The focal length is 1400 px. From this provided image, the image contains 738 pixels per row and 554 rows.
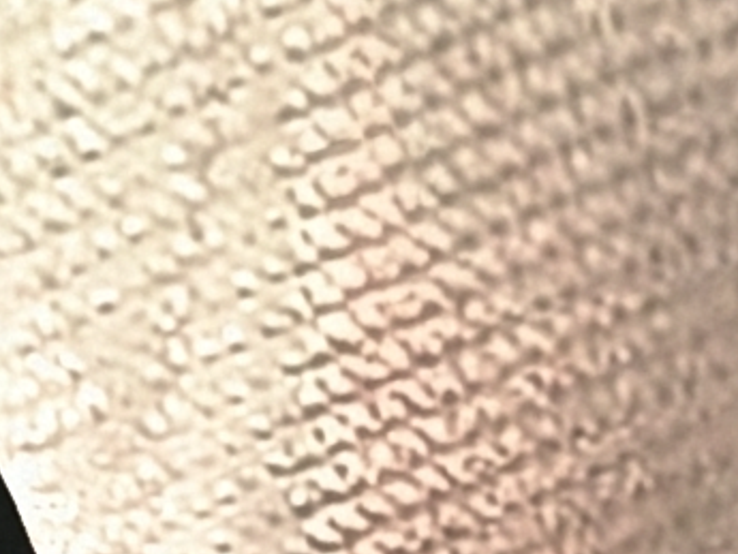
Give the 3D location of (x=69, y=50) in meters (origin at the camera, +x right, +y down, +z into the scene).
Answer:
(-0.068, -0.052, 0.321)

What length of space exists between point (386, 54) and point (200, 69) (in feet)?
0.141

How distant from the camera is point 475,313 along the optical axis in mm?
339

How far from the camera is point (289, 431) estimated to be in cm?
35.0

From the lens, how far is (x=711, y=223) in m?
0.331

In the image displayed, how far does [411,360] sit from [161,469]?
6.9 cm

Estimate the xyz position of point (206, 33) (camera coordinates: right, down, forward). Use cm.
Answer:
(-3.7, -5.6, 31.9)

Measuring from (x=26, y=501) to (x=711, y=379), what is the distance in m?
0.177

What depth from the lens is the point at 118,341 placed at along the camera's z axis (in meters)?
0.343

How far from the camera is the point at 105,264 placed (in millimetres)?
337

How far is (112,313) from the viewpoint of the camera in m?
0.341

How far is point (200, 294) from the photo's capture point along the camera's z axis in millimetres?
339

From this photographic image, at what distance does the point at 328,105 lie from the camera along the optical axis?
1.064 ft

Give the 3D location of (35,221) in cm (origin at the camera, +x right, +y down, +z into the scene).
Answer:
(-7.9, -1.3, 33.4)

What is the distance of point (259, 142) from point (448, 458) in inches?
3.65

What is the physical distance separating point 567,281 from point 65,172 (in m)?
0.122

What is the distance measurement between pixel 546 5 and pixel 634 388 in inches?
3.84

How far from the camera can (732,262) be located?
1.095 ft
